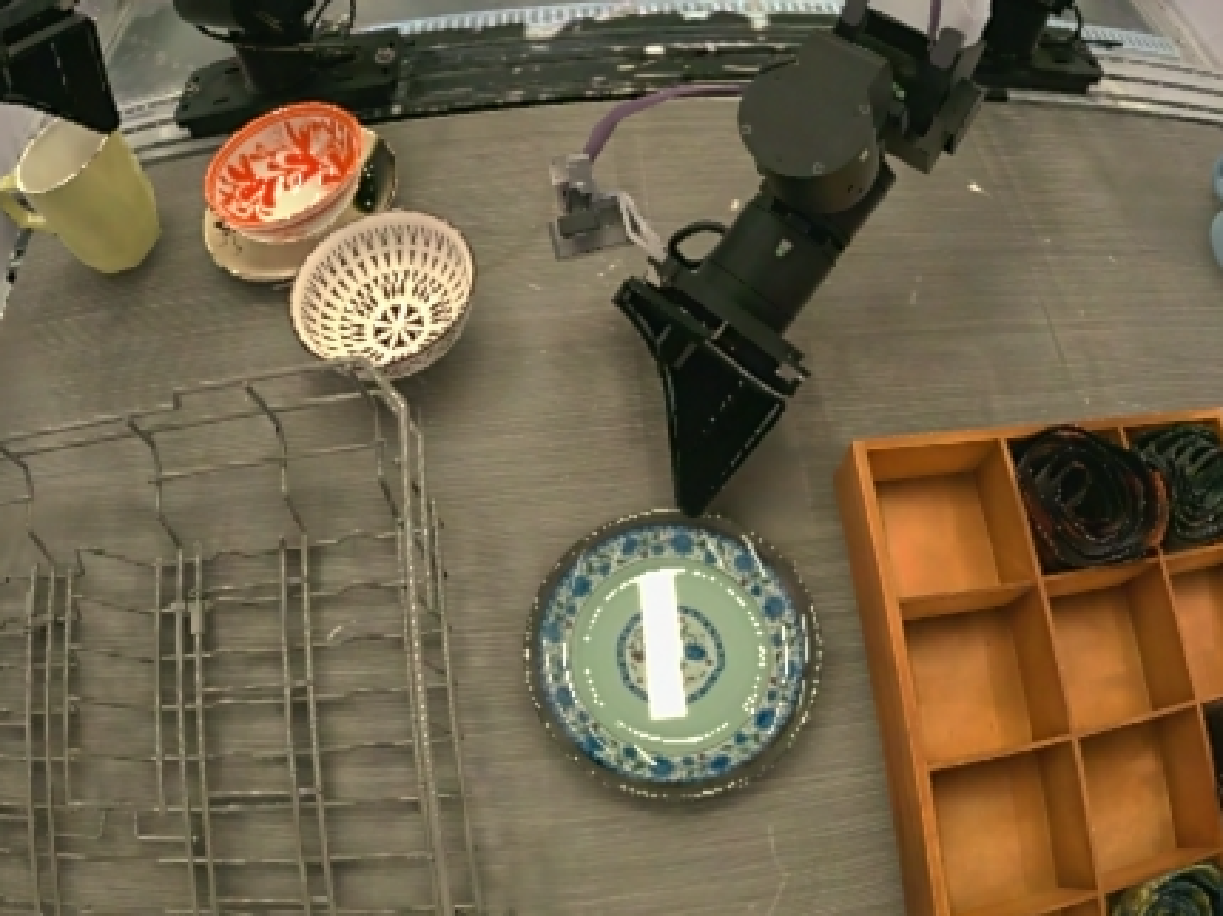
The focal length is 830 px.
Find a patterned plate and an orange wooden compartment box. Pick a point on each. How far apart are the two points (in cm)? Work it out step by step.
Patterned plate: at (652, 621), depth ~ 43.0 cm
Orange wooden compartment box: at (1090, 786), depth ~ 39.6 cm
Difference across the image ~ 26.3 cm
Depth difference = 43.0 - 39.6 = 3.4 cm
Total distance = sqrt(difference across the image**2 + depth difference**2) = sqrt(26.3**2 + 3.4**2) = 26.5 cm
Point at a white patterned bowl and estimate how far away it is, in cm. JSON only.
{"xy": [408, 314], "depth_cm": 49.7}
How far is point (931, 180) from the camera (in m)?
0.583
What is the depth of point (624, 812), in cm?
39.2
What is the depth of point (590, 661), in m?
0.420
